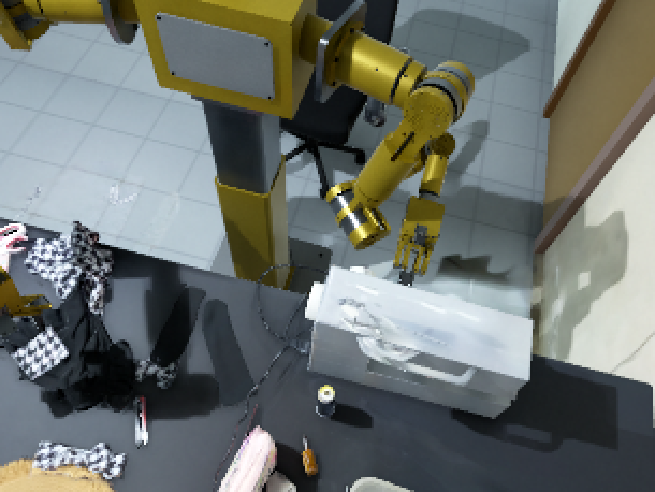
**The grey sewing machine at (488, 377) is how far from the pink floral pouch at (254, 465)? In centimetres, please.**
around 44.3 cm

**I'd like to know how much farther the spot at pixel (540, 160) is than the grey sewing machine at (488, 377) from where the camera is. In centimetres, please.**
around 159.7 cm

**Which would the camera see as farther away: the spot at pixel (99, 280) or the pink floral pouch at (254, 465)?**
the spot at pixel (99, 280)

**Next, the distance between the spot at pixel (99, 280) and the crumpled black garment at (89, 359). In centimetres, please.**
around 17.9 cm

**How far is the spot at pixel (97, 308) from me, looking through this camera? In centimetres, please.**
around 124.2 cm

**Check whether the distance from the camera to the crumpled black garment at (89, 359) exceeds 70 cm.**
yep

